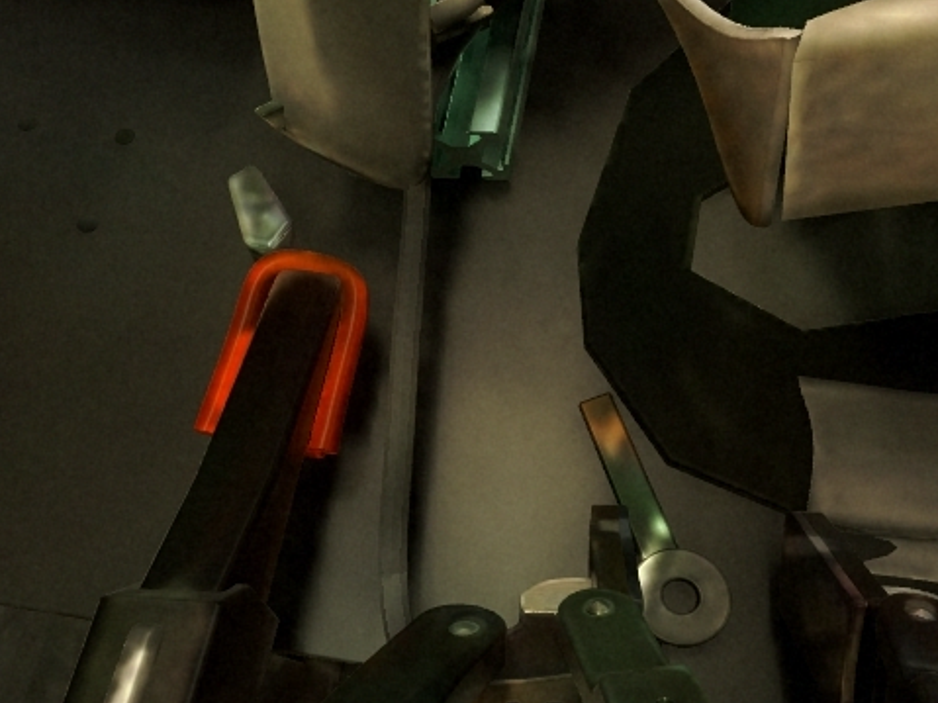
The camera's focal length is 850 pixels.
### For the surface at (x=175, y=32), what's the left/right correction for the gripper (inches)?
5 in to the left

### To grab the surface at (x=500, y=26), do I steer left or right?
left

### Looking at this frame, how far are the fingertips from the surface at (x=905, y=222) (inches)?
about 4 in

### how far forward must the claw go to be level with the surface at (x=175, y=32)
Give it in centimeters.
about 10 cm

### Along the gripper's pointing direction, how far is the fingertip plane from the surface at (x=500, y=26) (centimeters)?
about 7 cm

